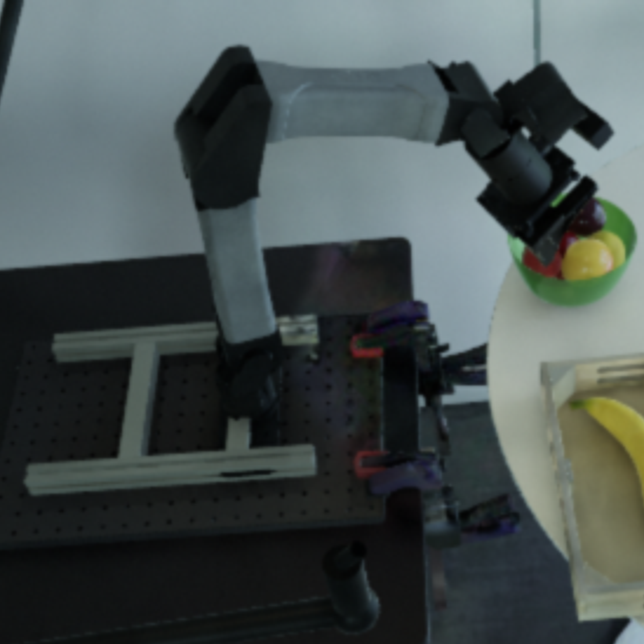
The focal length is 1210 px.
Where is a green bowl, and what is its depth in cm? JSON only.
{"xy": [572, 292], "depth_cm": 143.6}
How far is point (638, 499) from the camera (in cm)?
131.4
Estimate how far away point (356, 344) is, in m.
1.489
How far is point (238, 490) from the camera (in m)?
1.379
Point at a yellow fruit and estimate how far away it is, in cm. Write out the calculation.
Pixel: (579, 264)
Edges: (561, 259), (612, 259)
Apparent size = 612 - 561 = 51 px
Physical size ≈ 6.0 cm
Distance = focal length * physical size / apparent size = 1210 * 6.0 / 51 = 142.4 cm
